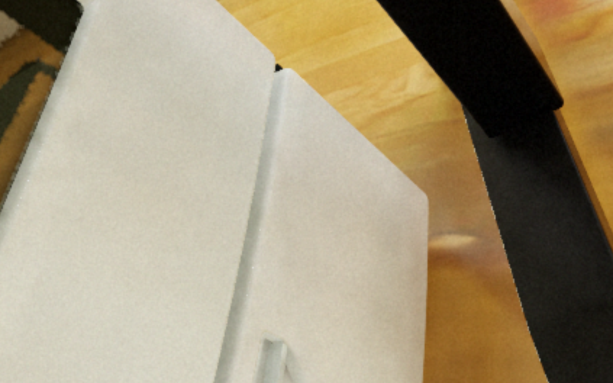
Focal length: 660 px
Depth reading at the point at column 134, row 357? -> approx. 34 centimetres
Compare the point at column 602, row 376 with the point at column 228, row 5: which one is closer to the camera? -> the point at column 602, row 376
Say the depth of the point at column 541, row 73. -> approx. 49 centimetres
Depth of the point at column 283, row 322 from the viewer? -> approx. 43 centimetres
Taking depth into account, what's the distance between the point at column 534, row 276 and the point at column 541, row 73? -> approx. 15 centimetres
